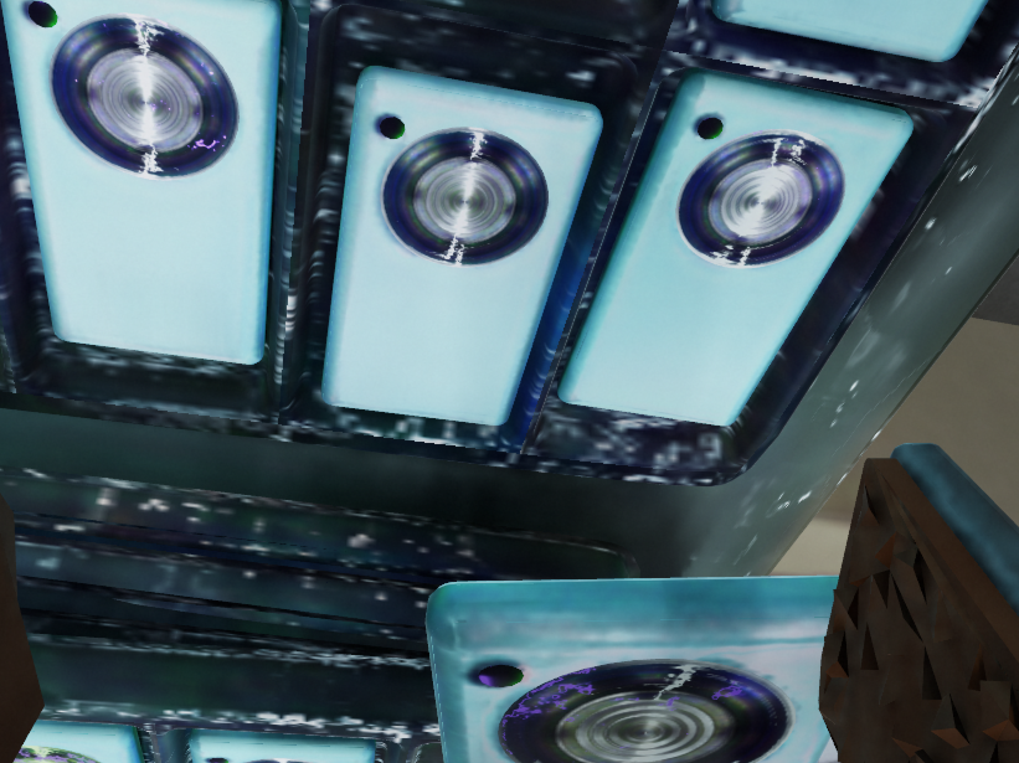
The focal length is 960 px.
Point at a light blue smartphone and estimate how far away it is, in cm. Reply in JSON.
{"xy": [94, 97], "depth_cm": 20.7}
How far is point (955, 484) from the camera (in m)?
0.068
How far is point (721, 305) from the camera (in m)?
0.252
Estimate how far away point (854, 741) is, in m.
0.076
